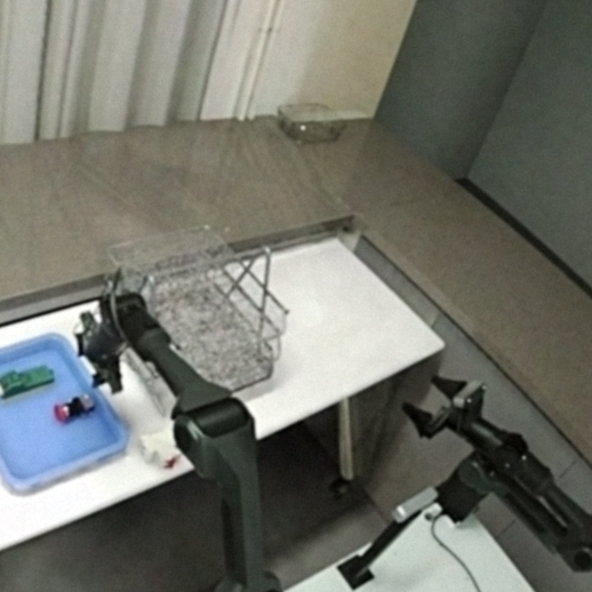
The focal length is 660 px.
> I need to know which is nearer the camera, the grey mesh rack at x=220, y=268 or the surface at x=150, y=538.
the grey mesh rack at x=220, y=268
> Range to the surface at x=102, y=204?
~1.60 metres
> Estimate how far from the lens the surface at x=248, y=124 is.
~2.18 metres
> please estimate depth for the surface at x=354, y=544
~2.08 metres
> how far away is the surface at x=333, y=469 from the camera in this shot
~2.29 metres
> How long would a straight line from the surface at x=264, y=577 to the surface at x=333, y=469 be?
~1.45 metres
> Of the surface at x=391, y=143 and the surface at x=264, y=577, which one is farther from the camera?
the surface at x=391, y=143
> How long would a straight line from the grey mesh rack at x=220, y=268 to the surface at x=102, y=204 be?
~0.39 metres
